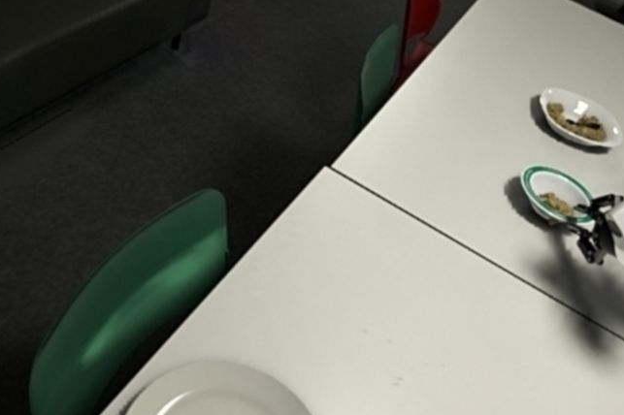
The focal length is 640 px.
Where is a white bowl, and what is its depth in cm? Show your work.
Position in the image: (613, 137)
Opposite edges: (540, 103), (621, 136)
Apparent span = sqrt((621 - 540)^2 + (136 - 103)^2) = 87 px
True span ≈ 20.9 cm
Distance = focal length * true span / apparent span = 640 * 20.9 / 87 = 153.7 cm
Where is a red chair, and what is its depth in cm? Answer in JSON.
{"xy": [425, 4], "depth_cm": 219.3}
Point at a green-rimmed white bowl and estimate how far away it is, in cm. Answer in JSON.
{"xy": [534, 185], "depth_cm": 133.2}
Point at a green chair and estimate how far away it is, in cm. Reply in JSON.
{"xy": [372, 79], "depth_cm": 166.5}
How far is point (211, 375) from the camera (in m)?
0.834
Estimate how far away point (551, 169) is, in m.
1.346
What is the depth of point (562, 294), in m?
1.150
